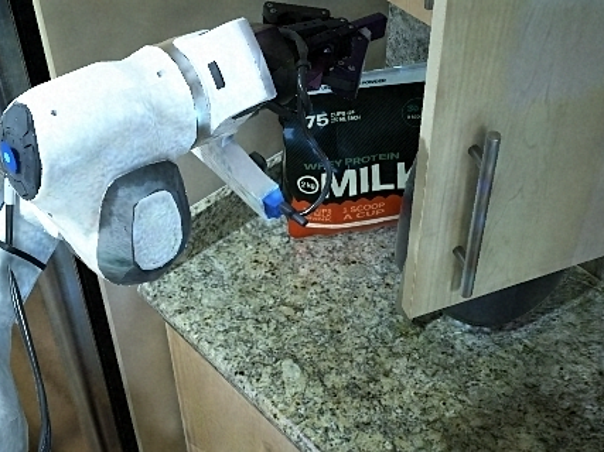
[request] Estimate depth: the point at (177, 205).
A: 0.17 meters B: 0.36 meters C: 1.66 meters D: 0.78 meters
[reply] D
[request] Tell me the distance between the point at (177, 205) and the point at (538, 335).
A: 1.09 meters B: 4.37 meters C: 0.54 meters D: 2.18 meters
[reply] A
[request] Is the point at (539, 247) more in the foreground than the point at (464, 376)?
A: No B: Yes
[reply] B
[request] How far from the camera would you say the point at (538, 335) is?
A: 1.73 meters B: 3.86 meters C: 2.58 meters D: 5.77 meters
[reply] A
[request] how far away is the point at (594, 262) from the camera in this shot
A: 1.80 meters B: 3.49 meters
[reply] A
